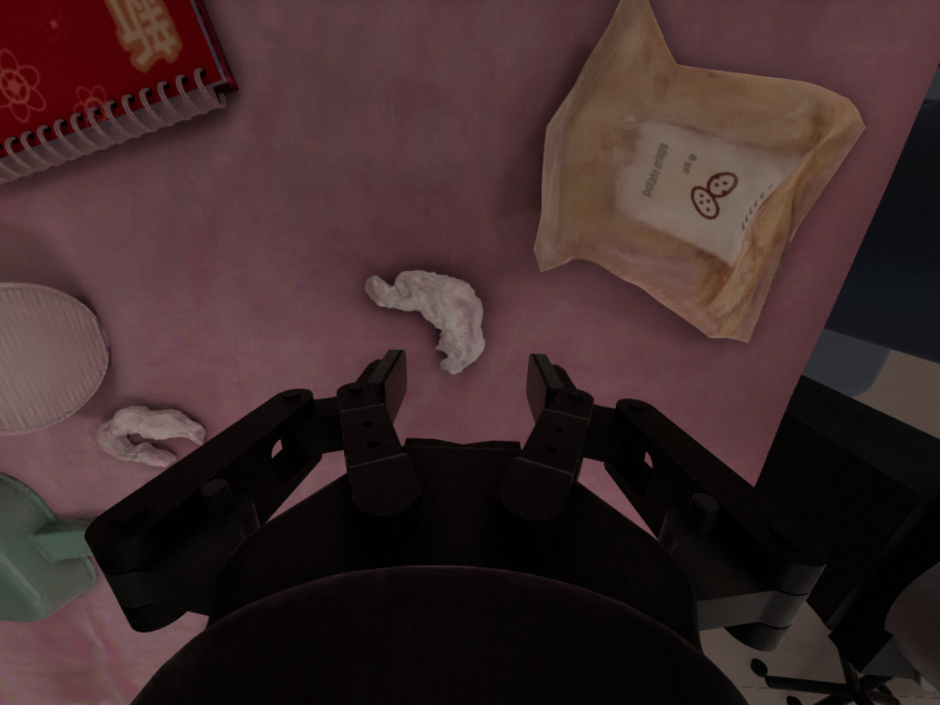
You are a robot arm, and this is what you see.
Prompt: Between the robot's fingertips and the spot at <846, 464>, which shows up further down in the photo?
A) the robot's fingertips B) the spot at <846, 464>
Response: B) the spot at <846, 464>

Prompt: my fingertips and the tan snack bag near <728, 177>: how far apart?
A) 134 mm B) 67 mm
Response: A) 134 mm

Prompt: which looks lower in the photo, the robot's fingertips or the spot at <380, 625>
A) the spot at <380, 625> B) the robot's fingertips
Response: A) the spot at <380, 625>

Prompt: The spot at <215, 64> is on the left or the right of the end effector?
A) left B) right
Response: A) left

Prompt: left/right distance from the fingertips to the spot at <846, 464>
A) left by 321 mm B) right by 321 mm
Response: B) right by 321 mm

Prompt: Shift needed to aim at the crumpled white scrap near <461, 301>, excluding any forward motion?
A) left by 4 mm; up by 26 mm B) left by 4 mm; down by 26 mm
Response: A) left by 4 mm; up by 26 mm

